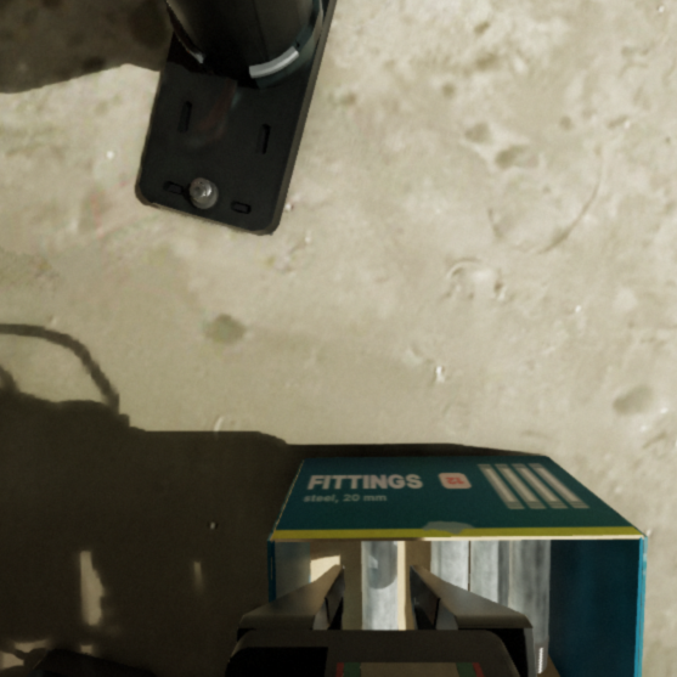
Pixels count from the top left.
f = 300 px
Please report the distance between the fingertips and pixel x=546, y=620. (in inches) -> 3.6
Gripper pointing at pixel x=438, y=567 with under 0.8 inches of offset from its axis? -> no
what's the forward distance to pixel x=560, y=607 from the fingertips along the approach axis
(in inches) -> 0.3
wrist view, fingers at pixel x=560, y=607, up or down? -> down
Pixel x=560, y=607 sideways from the fingers: how far, in inches? Count right as positive. -> 3.7
How far does the TCP still need to travel forward to reach the level of pixel x=438, y=567, in inches? -> 0.2
